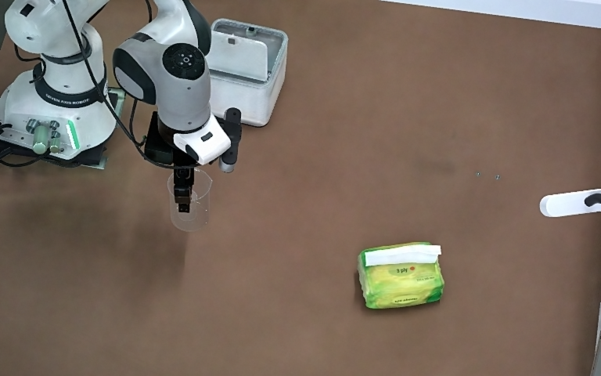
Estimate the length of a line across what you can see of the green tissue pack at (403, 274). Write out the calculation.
Actual size ≈ 14.2 cm
Edge pixels: (360, 282), (440, 268)
Size in pixels = √((440 − 360)² + (282 − 268)²) = 81 px
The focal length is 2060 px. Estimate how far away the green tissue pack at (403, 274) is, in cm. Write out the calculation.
Depth = focal length × actual size / size in pixels = 2060 × 14.2 / 81 = 361.1 cm
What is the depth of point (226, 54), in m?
3.738
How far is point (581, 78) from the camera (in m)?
3.945
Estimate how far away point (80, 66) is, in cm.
362.7
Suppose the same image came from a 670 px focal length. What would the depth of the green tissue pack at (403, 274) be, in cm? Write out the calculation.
Depth = focal length × actual size / size in pixels = 670 × 14.2 / 81 = 117.5 cm
